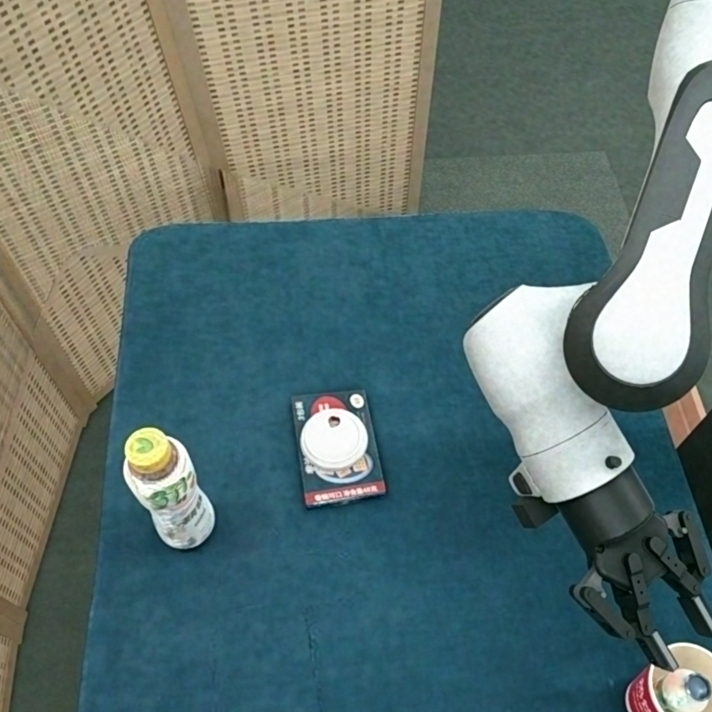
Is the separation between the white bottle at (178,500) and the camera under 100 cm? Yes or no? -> yes
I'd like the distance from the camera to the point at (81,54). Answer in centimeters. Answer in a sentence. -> I'd estimate 119.2 cm.
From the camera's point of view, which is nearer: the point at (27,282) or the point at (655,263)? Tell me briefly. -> The point at (655,263), it seems.
